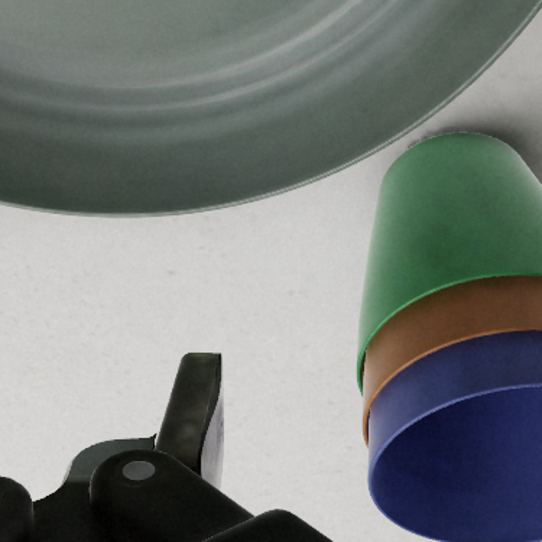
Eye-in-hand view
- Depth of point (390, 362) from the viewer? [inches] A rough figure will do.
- 9 in.
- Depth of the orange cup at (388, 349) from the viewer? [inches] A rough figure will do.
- 9 in.
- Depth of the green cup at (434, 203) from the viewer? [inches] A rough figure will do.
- 10 in.
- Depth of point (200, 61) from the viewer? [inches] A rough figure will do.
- 10 in.
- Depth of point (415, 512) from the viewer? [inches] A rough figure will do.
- 10 in.
